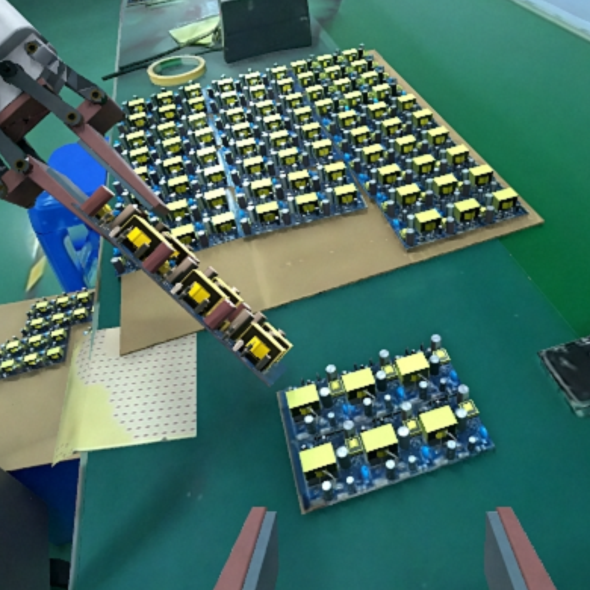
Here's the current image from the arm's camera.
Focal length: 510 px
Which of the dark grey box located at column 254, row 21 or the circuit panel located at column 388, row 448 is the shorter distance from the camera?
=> the circuit panel
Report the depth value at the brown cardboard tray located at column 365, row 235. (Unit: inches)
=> 20 inches
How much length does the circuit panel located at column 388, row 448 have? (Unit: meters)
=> 0.13 meters
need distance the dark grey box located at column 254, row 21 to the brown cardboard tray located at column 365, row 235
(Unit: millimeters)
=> 547 millimeters
